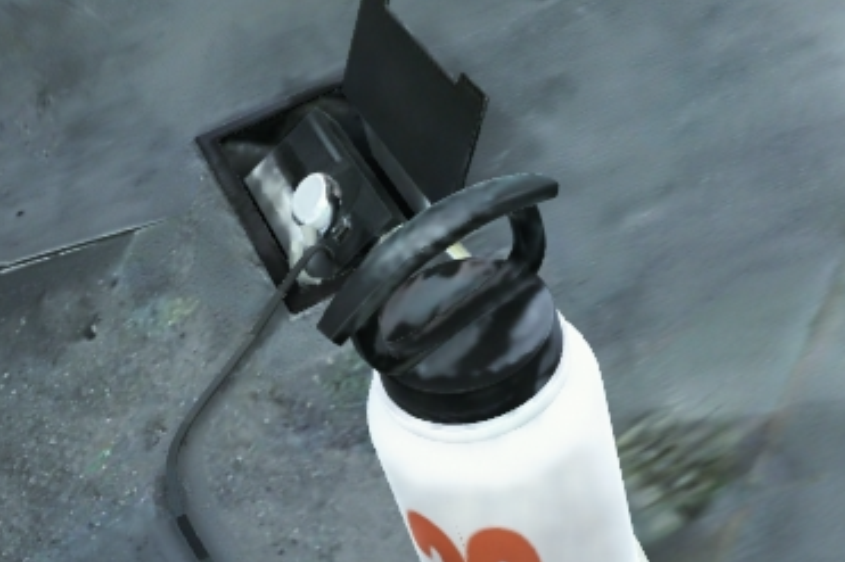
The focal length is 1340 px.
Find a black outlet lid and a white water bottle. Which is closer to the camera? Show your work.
Black outlet lid: at (442, 117), depth: about 88.8 cm
White water bottle: at (515, 499), depth: about 48.4 cm
Comparison: 48.4 < 88.8
Answer: white water bottle
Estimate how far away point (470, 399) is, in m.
0.46
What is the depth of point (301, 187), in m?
0.95
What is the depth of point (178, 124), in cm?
102.4
